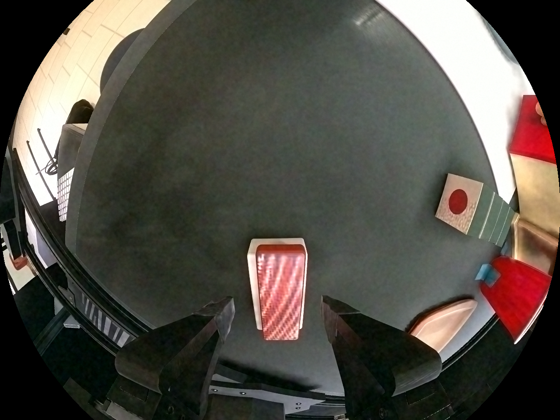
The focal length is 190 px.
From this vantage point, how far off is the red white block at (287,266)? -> 9.5 cm
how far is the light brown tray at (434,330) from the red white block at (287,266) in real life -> 26.7 cm
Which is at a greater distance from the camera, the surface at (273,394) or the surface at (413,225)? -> The surface at (273,394)
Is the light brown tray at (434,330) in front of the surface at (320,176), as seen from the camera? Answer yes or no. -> No
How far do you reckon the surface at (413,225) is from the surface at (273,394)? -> 23.5 cm
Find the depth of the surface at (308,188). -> 11.4 cm
